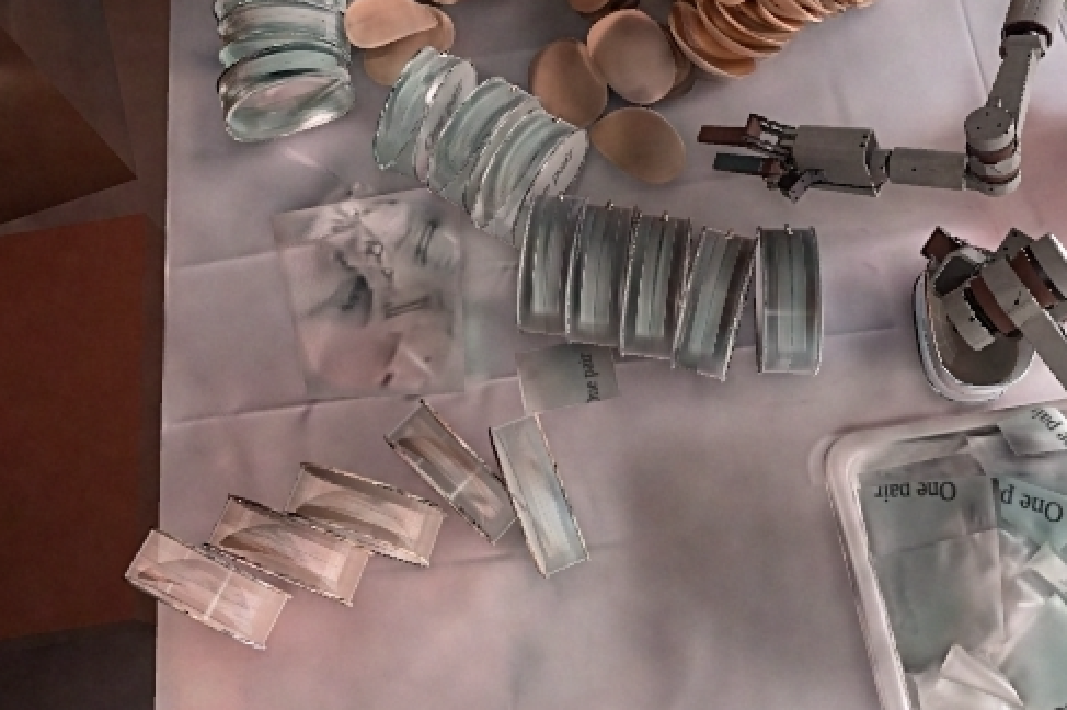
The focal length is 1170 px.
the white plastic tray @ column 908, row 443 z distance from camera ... 1.152 m
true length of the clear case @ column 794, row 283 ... 0.155 m
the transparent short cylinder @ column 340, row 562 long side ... 0.155 m
